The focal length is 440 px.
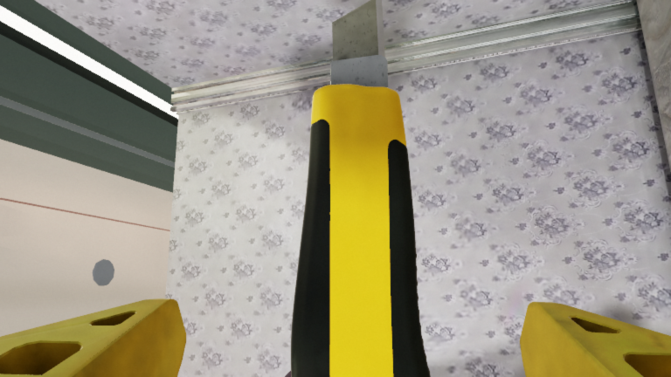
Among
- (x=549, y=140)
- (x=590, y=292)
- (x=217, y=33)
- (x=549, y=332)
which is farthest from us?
(x=217, y=33)

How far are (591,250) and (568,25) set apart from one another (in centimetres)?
38.7

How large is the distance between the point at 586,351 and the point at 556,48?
852mm

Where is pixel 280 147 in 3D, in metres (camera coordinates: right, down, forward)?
(-0.116, -0.088, 0.935)

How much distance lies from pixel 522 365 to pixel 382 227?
691mm

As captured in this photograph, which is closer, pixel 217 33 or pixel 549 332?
pixel 549 332

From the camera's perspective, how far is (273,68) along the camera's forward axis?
95.1 cm

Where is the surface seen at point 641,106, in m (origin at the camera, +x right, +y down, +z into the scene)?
(0.503, -0.134, 0.721)

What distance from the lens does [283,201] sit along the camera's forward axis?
905 mm

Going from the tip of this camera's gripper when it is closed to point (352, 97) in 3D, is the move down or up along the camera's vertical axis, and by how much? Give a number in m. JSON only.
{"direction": "up", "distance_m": 0.057}

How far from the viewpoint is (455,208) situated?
2.574 ft

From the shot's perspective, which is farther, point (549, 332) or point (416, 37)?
point (416, 37)

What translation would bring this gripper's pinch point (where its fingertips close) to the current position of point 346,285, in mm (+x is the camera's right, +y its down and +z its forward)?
(1, -1, 31)

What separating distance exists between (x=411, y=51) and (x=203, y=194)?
53.8 centimetres

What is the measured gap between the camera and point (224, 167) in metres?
0.972

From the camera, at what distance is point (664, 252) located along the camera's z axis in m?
0.668

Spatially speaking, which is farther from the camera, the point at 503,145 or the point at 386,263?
the point at 503,145

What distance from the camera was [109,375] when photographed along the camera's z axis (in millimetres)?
69

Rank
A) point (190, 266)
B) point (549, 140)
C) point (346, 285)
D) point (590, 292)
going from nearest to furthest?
point (346, 285), point (590, 292), point (549, 140), point (190, 266)

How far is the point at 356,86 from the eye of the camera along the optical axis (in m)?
0.141

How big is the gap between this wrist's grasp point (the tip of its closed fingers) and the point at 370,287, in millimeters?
31

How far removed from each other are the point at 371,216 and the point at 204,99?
3.136ft

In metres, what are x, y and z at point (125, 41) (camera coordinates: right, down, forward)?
(-0.404, -0.283, 0.843)

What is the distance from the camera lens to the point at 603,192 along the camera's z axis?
71.3cm

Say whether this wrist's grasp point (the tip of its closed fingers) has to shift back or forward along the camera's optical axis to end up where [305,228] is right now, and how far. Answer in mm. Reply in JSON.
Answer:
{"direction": "forward", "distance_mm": 38}

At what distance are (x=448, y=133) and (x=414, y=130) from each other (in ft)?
0.211

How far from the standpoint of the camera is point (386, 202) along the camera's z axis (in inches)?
5.09
